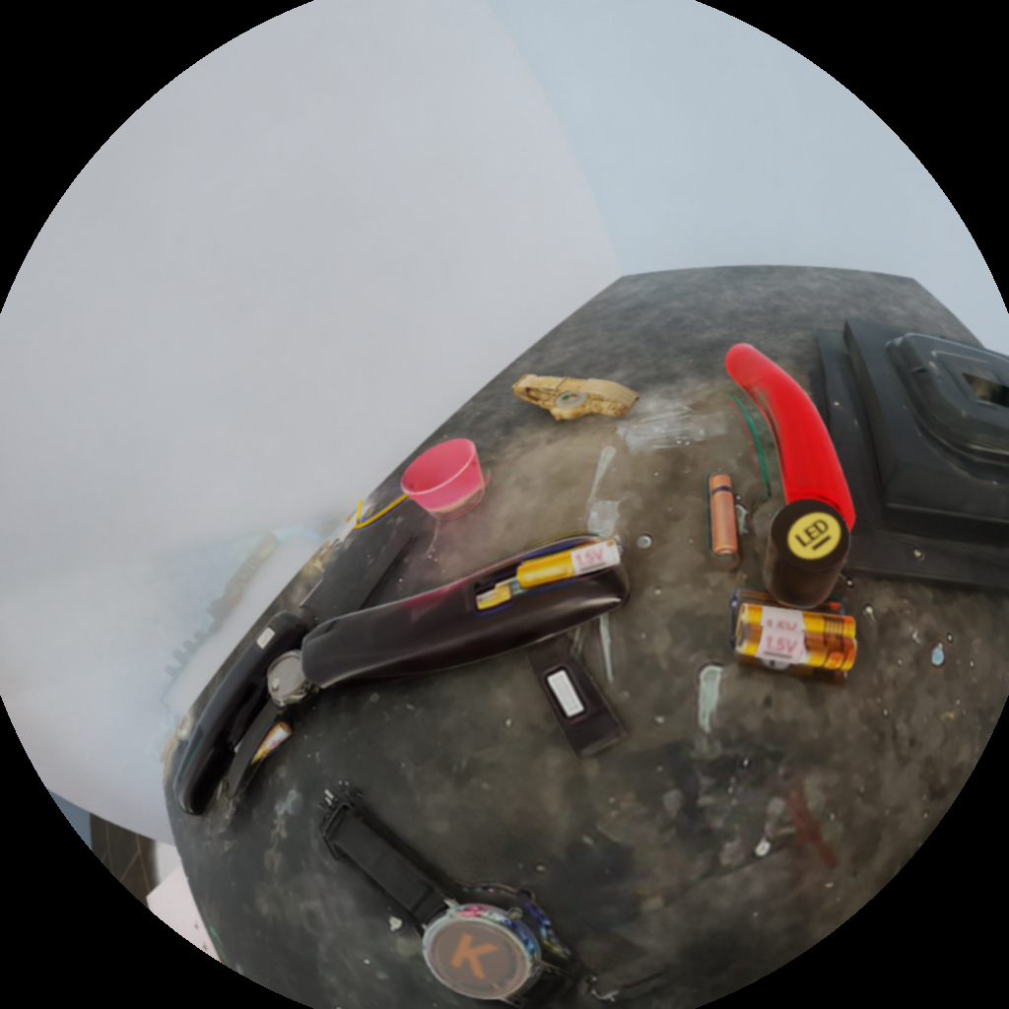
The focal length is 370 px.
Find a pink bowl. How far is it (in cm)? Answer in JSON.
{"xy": [437, 477], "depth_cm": 27.7}
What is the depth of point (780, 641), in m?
0.10
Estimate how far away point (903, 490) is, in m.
0.11
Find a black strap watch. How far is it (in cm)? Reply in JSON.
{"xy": [356, 840], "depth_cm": 10.2}
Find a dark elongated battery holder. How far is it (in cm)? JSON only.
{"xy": [497, 612], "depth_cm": 15.1}
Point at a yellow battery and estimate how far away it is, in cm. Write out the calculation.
Location: (571, 563)
Opposite edges: (518, 579), (620, 549)
Span in the image = √((620 - 518)² + (579 - 549)²) = 106 px
Actual span ≈ 4.4 cm
Distance from the camera = focal length × actual span / span in the image = 370 × 4.4 / 106 = 15.4 cm
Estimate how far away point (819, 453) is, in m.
0.12
